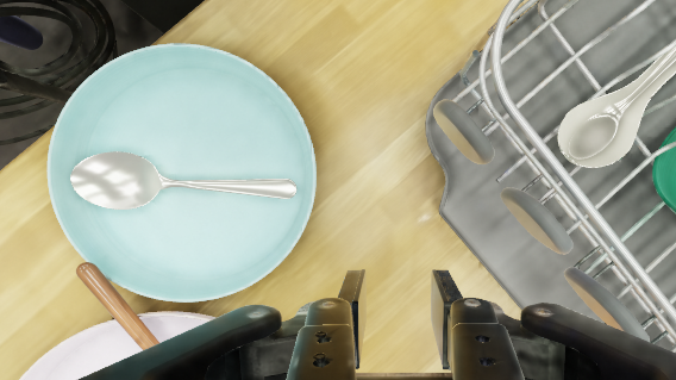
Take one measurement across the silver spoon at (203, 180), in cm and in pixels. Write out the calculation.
Actual size ≈ 15.8 cm
Opposite edges: (70, 180), (292, 180)
Size in pixels = 292 − 70 = 222 px
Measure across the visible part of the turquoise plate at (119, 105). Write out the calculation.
Actual size ≈ 18.7 cm
Opposite edges: (88, 78), (275, 266)
Size in pixels = √((275 − 88)² + (266 − 78)²) = 265 px
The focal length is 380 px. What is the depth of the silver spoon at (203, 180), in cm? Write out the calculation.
Distance = focal length × actual size / size in pixels = 380 × 15.8 / 222 = 27.0 cm
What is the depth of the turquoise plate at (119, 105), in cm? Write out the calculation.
Distance = focal length × actual size / size in pixels = 380 × 18.7 / 265 = 26.8 cm
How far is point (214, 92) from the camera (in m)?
0.291
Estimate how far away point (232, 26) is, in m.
0.293
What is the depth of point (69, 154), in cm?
27.6
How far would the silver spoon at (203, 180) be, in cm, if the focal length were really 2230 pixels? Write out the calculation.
Distance = focal length × actual size / size in pixels = 2230 × 15.8 / 222 = 158.7 cm
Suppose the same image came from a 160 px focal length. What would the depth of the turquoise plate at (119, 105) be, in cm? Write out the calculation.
Distance = focal length × actual size / size in pixels = 160 × 18.7 / 265 = 11.3 cm
